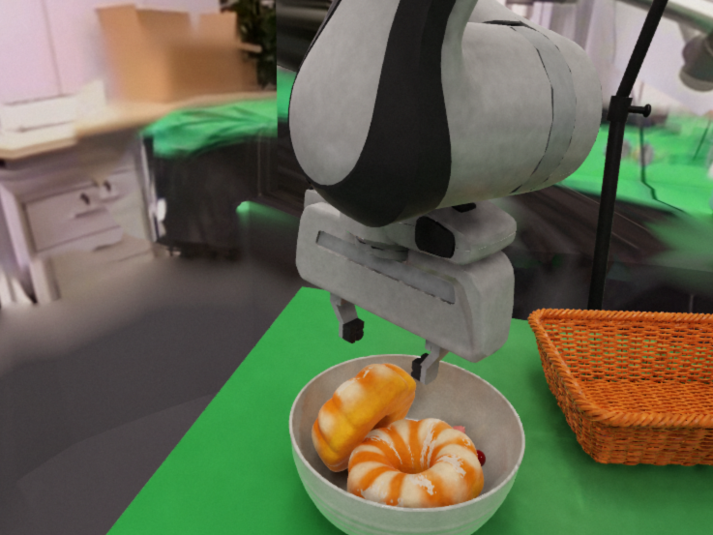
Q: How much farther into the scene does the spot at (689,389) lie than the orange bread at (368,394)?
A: 8.5 in.
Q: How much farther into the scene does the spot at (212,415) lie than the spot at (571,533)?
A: 5.0 in.
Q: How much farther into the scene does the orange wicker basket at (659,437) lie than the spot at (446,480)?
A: 4.3 in.
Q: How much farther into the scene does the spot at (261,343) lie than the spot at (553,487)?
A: 8.6 in.
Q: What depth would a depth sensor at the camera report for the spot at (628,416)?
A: 19.7 in.
